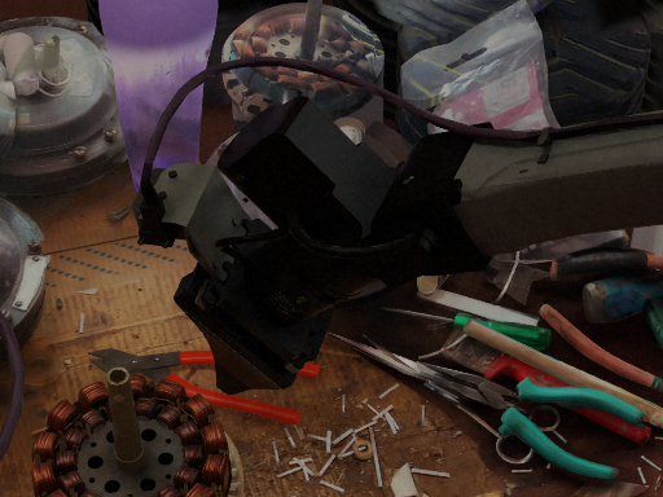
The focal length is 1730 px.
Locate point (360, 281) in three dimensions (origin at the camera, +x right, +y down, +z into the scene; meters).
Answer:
(0.018, 0.021, 1.081)

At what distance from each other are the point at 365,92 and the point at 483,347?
0.724 ft

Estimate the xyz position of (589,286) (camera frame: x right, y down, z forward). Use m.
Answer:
(0.191, 0.028, 1.277)

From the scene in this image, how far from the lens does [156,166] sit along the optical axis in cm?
133.4

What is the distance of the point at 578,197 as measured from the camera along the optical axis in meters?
0.957

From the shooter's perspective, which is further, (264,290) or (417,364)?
(417,364)

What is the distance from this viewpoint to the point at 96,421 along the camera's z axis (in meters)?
1.097

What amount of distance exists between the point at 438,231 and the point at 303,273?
125mm

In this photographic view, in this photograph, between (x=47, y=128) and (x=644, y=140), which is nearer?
(x=644, y=140)

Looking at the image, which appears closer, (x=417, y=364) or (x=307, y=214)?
(x=307, y=214)

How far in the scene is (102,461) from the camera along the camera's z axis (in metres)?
1.086

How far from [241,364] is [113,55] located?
0.256m

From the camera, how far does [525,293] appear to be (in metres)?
1.302

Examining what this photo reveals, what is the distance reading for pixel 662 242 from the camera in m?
1.307

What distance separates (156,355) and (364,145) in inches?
11.63

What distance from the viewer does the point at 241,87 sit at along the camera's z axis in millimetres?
1334

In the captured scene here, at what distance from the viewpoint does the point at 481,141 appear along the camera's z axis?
1013 millimetres
